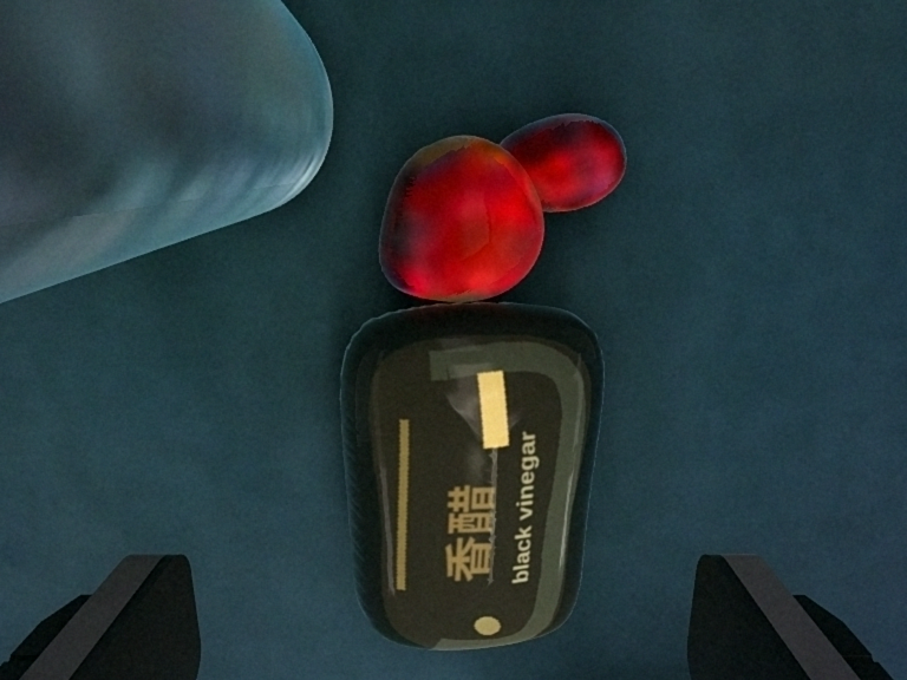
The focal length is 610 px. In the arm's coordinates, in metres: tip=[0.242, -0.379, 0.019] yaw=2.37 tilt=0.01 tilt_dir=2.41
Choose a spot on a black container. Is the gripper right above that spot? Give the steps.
Black container: at (509, 448)
Going straight down, the gripper lands at: (445, 497)
Offset right in the image ≈ 0.012 m
Offset up in the image ≈ 0.010 m
Image right, in the arm's axes = (cos(yaw), sin(yaw)) = (cos(2.37), sin(2.37)) = (-0.717, 0.697)
Image up, in the arm's axes = (-sin(yaw), cos(yaw)) = (-0.697, -0.717)
Move = offset right × image right + offset up × image up = 0.012 × (-0.717, 0.697) + 0.010 × (-0.697, -0.717) = (-0.016, 0.001) m
New position = tip + move = (0.242, -0.379) + (-0.016, 0.001) = (0.226, -0.378) m
Distance to move = √((-0.016)² + 0.001²) = 0.016 m
Lined up (within 0.02 m)? 0.016 < 0.02, so yes
